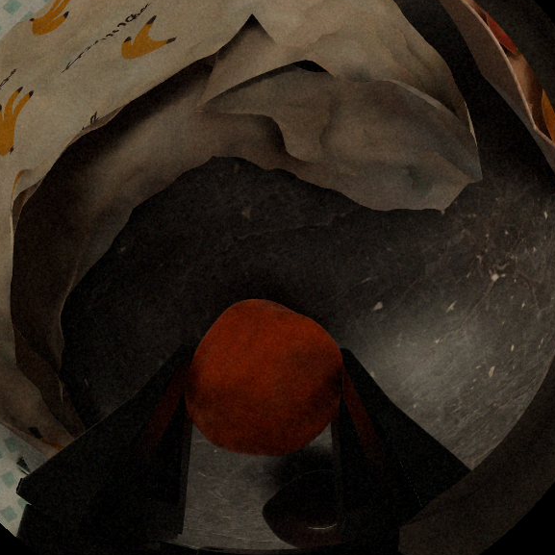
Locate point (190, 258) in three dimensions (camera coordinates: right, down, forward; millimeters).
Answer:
(-43, -9, 124)

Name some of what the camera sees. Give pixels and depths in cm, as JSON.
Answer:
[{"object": "small orange", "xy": [264, 402], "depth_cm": 7.0}, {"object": "cream bag", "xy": [42, 193], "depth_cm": 13.7}]

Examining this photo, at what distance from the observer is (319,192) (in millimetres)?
114

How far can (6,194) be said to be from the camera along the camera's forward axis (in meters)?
0.090

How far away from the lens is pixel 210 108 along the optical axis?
4.00 inches

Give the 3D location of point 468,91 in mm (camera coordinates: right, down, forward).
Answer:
(121, -108, 97)

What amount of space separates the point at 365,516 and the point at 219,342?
0.071m

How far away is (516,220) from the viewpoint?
10.0 centimetres

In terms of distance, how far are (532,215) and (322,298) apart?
0.463ft

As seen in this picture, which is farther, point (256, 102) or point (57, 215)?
point (57, 215)

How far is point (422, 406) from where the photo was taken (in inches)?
4.48

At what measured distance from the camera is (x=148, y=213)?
126 millimetres

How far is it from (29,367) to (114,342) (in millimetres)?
88

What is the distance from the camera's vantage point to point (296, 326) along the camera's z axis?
8.2 cm

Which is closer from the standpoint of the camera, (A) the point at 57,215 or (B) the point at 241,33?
(B) the point at 241,33

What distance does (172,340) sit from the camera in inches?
5.05

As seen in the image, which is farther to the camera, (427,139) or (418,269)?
(418,269)

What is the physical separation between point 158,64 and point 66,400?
0.240 meters
